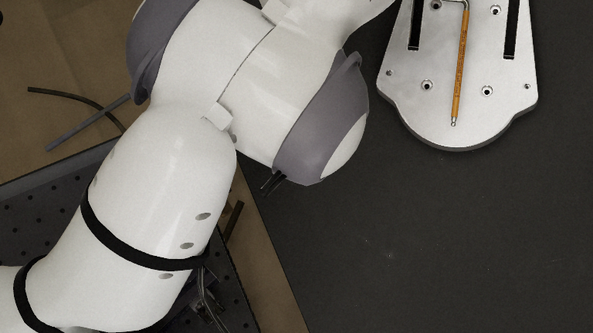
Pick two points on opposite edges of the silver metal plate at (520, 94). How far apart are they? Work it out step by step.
True span ≈ 18.4 cm
Opposite edges: (377, 75), (536, 75)
Apparent span = 536 - 377 = 159 px
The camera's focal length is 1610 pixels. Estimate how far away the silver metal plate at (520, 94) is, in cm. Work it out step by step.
Distance from the camera = focal length · true span / apparent span = 1610 · 18.4 / 159 = 186.3 cm
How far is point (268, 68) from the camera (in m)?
1.310
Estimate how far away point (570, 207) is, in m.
1.847
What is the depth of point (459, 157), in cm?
187.3
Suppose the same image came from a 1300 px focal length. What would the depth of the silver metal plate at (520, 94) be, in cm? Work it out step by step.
Distance from the camera = focal length · true span / apparent span = 1300 · 18.4 / 159 = 150.4 cm
